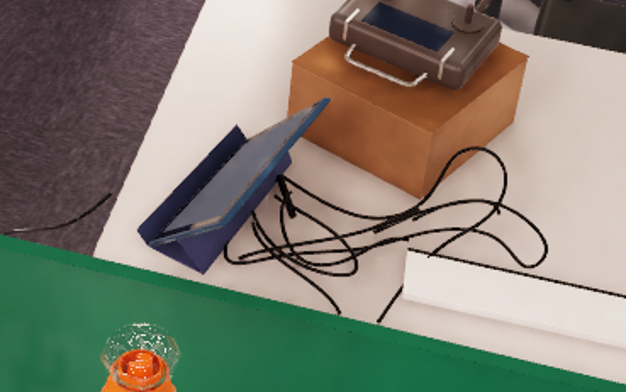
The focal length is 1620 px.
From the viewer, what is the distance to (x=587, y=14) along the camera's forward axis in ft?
9.051

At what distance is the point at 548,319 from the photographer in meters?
1.829

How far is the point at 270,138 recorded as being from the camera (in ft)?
6.218

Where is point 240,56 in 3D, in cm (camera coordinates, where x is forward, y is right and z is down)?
(215.4, -9.7, -18.5)

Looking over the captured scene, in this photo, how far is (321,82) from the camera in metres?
1.967

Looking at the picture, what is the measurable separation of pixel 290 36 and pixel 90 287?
55.3 centimetres

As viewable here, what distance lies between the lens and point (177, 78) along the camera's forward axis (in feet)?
6.914

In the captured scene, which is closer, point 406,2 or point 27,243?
point 27,243

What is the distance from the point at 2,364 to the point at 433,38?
0.652 metres

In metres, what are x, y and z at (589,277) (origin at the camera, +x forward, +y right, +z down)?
(1.903, 0.323, 0.095)

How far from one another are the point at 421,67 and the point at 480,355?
379mm

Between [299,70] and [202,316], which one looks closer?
[202,316]

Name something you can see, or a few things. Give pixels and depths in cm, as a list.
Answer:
- tablet [245,179]: 179.6 cm
- remote control [452,31]: 197.8 cm
- flat white box [555,296]: 185.8 cm

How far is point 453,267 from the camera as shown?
187.8cm

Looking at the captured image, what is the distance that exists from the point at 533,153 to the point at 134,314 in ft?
1.915

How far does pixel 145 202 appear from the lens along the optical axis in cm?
192.8

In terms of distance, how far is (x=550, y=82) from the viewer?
2.174m
